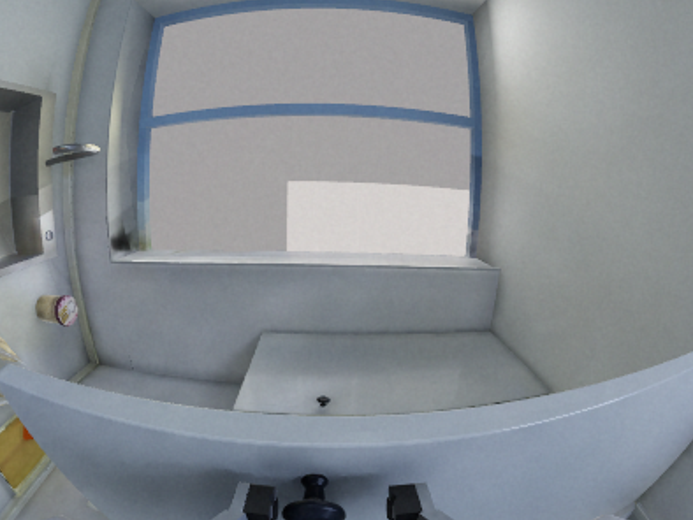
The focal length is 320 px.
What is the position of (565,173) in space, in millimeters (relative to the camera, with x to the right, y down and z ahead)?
(546, -221, 637)

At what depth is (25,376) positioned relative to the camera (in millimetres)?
99

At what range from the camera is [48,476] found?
52.2 cm

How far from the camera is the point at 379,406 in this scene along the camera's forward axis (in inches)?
25.38

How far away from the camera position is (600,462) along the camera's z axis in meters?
0.145

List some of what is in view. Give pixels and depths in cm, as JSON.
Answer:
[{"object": "sink", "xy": [9, 246], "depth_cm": 67.8}, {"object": "tray", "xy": [25, 450], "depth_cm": 48.7}]

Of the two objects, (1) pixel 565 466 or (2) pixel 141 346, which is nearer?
(1) pixel 565 466

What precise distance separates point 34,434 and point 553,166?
1.008 metres

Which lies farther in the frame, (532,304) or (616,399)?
(532,304)

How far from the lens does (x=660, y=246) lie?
36.5 cm

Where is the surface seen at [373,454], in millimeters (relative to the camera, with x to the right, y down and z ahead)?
(11, 75, 106)

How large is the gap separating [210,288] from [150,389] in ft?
1.457

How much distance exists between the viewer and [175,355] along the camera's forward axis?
0.981 metres

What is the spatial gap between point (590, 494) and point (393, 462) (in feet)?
0.871

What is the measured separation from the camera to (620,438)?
13.4cm

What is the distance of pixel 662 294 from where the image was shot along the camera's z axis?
0.357m

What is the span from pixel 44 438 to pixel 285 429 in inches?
6.63
